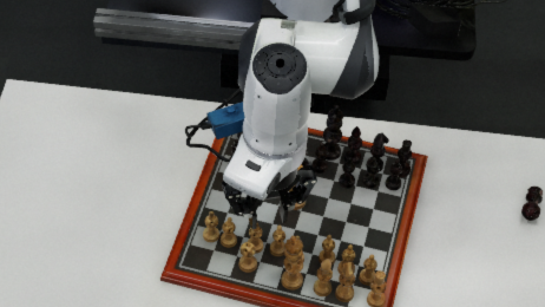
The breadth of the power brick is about 0.2 feet.
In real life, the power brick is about 0.3 feet long.
